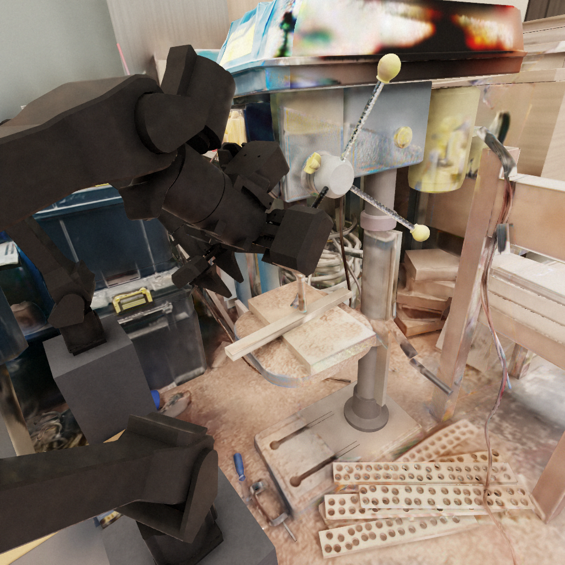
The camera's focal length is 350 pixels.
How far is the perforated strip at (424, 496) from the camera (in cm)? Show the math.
Actual size ~ 36.2 cm
Endpoints: (359, 496), (529, 497)
Apparent size = sqrt((529 - 359)**2 + (497 - 496)**2) = 170 px
Depth = focal length * actual size / apparent size = 350 * 36.2 / 170 = 74.5 cm
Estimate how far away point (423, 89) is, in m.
0.572
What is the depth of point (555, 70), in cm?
91.0
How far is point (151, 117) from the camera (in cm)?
21.2
